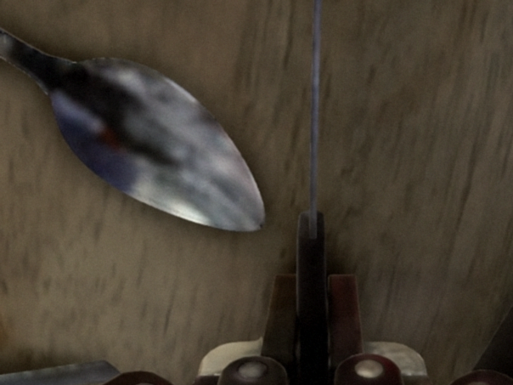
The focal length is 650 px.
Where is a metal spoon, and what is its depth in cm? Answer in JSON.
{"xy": [155, 148], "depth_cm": 14.4}
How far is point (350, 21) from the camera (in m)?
0.135
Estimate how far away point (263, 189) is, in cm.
15.0
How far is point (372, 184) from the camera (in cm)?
15.0
